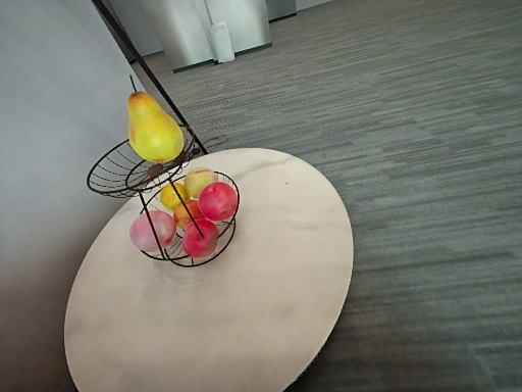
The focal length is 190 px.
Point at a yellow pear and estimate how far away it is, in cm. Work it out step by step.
Pixel: (154, 128)
Opposite edges: (129, 137), (161, 108)
Size in pixels = √((161 - 129)² + (137 - 108)²) = 43 px
Actual size ≈ 5.7 cm
Distance from the camera = focal length × actual size / size in pixels = 190 × 5.7 / 43 = 25.2 cm
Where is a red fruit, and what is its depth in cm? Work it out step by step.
Pixel: (192, 247)
Opposite edges: (194, 258), (207, 219)
Size in pixels = √((207 - 194)² + (258 - 219)²) = 41 px
Actual size ≈ 7.1 cm
Distance from the camera = focal length × actual size / size in pixels = 190 × 7.1 / 41 = 32.9 cm
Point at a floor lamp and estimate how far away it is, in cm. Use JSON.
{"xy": [105, 14], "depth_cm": 53.0}
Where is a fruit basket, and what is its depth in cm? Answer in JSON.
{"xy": [155, 167], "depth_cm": 30.5}
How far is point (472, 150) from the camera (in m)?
0.83
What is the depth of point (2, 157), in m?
0.46
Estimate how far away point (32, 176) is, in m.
0.51
